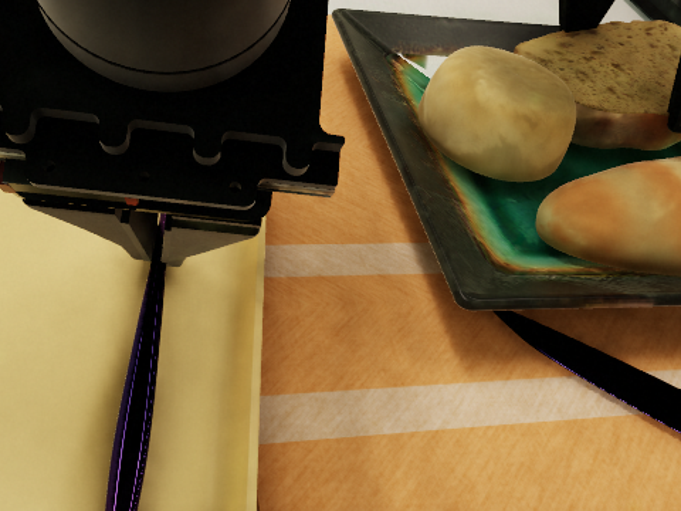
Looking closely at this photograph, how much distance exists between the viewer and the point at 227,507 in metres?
0.198

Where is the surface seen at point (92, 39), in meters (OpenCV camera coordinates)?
(-0.047, -0.041, 0.145)

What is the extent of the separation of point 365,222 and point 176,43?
0.559 ft

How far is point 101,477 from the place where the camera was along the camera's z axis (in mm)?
201

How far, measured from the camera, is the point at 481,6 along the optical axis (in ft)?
1.618

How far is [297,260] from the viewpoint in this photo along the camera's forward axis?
0.281m

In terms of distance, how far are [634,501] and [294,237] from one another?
0.144m

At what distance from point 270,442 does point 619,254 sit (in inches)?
5.79

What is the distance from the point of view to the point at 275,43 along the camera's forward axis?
171 mm

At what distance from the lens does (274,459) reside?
0.218m

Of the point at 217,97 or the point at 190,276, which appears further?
the point at 190,276

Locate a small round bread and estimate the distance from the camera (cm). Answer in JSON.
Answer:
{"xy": [477, 108], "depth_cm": 30.7}

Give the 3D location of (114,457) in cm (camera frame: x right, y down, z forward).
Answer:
(-5.9, 5.3, 20.0)

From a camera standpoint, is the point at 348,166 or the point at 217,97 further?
the point at 348,166

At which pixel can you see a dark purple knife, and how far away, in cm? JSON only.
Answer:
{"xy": [617, 383], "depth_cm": 26.2}

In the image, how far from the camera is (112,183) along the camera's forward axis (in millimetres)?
165

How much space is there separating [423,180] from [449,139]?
33 millimetres

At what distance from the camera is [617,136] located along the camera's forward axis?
354 millimetres

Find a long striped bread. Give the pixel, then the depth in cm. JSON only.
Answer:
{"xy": [619, 213], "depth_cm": 28.3}

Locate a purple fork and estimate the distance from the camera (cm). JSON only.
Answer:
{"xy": [136, 449], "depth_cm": 20.3}

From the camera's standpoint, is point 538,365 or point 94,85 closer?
point 94,85
